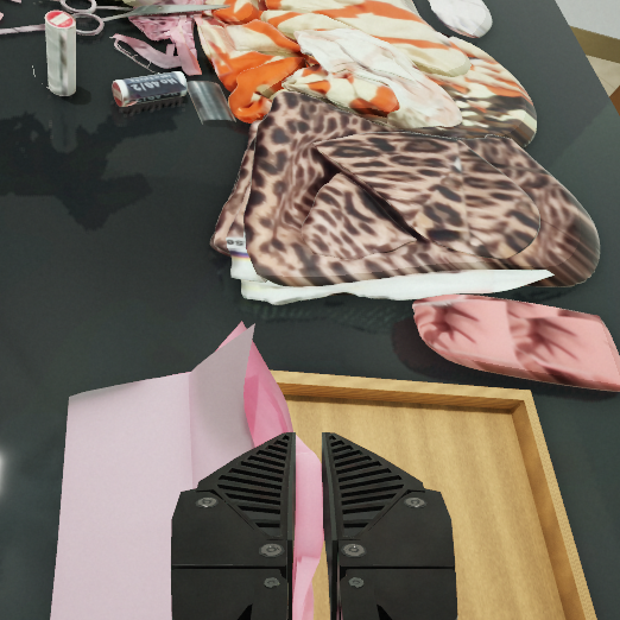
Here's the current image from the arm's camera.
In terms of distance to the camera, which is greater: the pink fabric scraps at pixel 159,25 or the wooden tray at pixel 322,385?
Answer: The pink fabric scraps.
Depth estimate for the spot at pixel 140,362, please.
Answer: 363 mm.
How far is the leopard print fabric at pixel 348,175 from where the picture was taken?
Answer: 464 mm.
